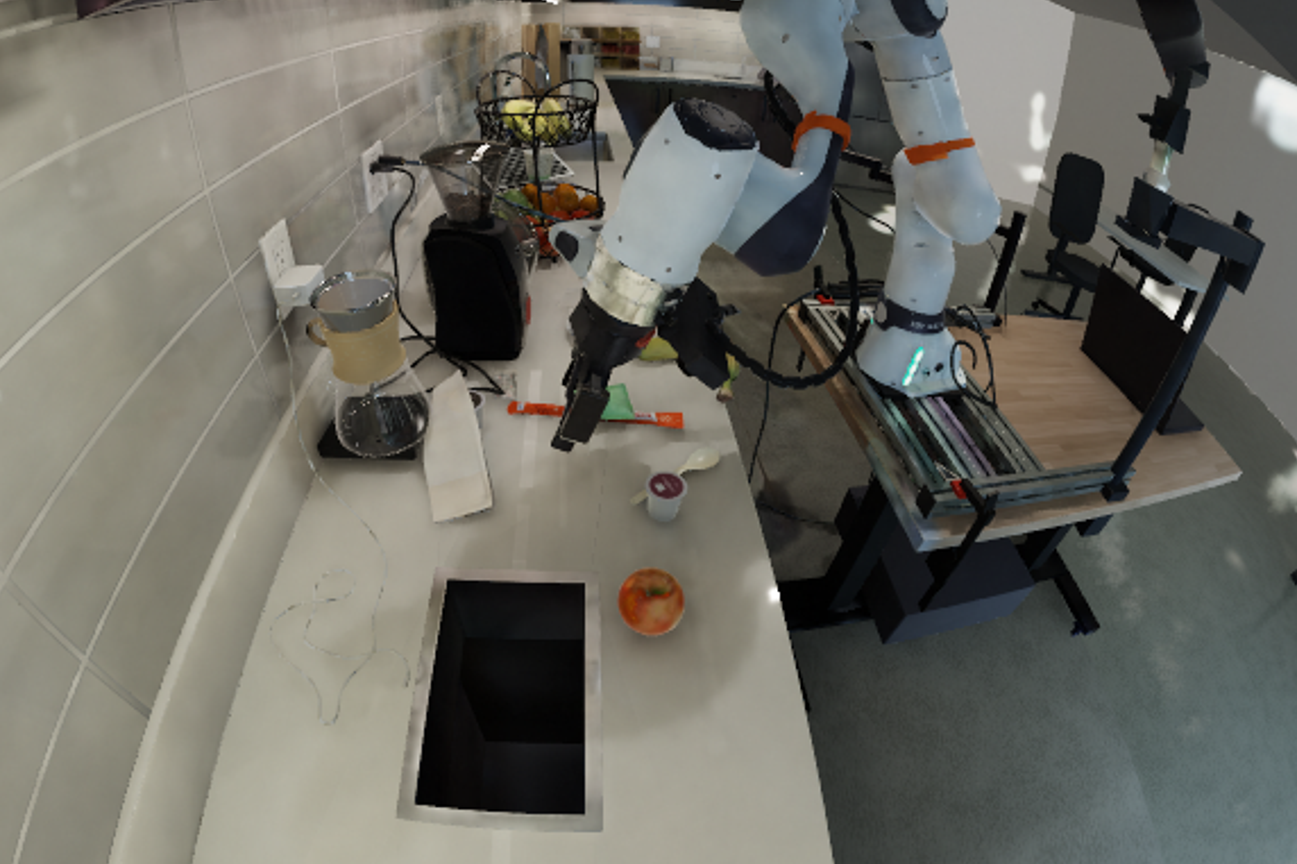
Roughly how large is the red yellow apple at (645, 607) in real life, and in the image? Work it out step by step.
Real size ≈ 6.5 cm
Edges: (628, 625), (675, 578)
Size in pixels = √((675 - 628)² + (625 - 578)²) = 66 px
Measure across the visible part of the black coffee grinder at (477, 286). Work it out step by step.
Real size ≈ 14.9 cm
Edges: (433, 291), (528, 281)
Size in pixels = √((528 - 433)² + (291 - 281)²) = 96 px
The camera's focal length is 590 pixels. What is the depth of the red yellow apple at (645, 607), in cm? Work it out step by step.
Distance from the camera = focal length · real size / size in pixels = 590 · 6.5 / 66 = 58.1 cm
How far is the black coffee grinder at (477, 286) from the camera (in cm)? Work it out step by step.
Distance from the camera = focal length · real size / size in pixels = 590 · 14.9 / 96 = 91.6 cm
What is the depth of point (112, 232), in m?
0.357
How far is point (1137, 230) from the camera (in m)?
0.227
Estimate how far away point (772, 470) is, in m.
1.968
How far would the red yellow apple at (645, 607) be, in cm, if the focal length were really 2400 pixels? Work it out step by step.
Distance from the camera = focal length · real size / size in pixels = 2400 · 6.5 / 66 = 236.4 cm
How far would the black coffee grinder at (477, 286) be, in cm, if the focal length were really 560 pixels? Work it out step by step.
Distance from the camera = focal length · real size / size in pixels = 560 · 14.9 / 96 = 86.9 cm
